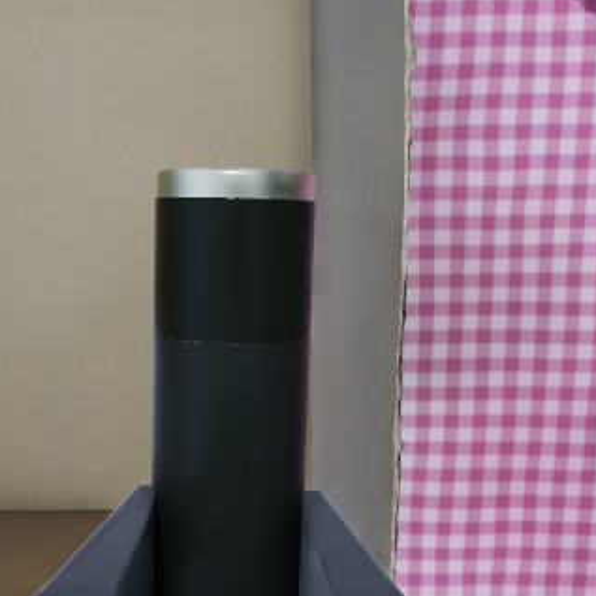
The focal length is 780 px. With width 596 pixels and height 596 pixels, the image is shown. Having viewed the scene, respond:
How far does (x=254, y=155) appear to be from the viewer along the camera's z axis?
0.234m

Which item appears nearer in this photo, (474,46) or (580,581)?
(474,46)

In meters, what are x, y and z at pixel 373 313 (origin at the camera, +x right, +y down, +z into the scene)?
(0.014, 0.003, 0.155)

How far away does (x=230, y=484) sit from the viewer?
0.096 meters

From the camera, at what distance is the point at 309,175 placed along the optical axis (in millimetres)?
98

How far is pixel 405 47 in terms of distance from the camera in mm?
130

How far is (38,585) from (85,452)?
0.054 metres

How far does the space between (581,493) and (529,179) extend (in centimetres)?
10.0

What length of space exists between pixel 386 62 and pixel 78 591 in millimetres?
105

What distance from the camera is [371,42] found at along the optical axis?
153 millimetres

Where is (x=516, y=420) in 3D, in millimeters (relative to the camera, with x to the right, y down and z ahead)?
(67, 38, 250)

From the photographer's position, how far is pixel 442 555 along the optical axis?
0.832ft

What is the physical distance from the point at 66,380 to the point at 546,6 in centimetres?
18.1

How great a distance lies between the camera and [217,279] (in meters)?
0.093

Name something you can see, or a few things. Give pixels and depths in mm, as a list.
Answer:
- black tube [249, 262]: 93 mm

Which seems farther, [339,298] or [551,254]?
[551,254]

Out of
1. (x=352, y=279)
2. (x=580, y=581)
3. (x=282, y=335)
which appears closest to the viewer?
(x=282, y=335)

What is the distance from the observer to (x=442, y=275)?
0.243 m
